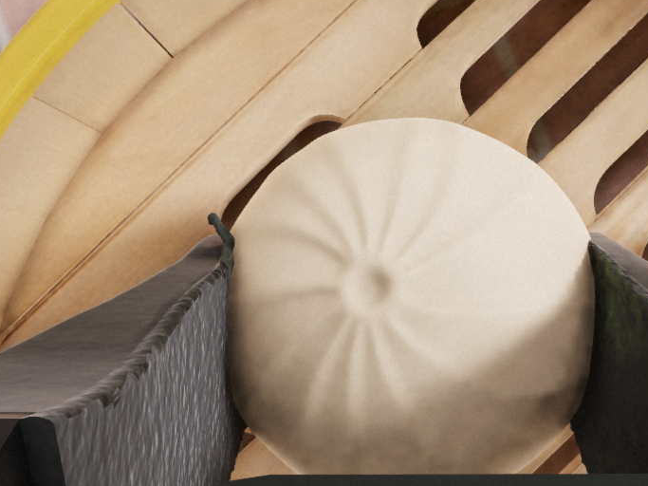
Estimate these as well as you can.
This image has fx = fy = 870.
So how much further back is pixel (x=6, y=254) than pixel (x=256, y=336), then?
4.3 cm.
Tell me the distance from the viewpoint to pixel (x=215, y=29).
15.2 cm.
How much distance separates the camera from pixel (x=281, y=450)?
10.7 cm.
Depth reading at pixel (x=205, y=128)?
15.2 cm.
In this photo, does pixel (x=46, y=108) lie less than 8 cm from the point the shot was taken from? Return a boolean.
False
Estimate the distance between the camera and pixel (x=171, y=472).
8.2 cm.
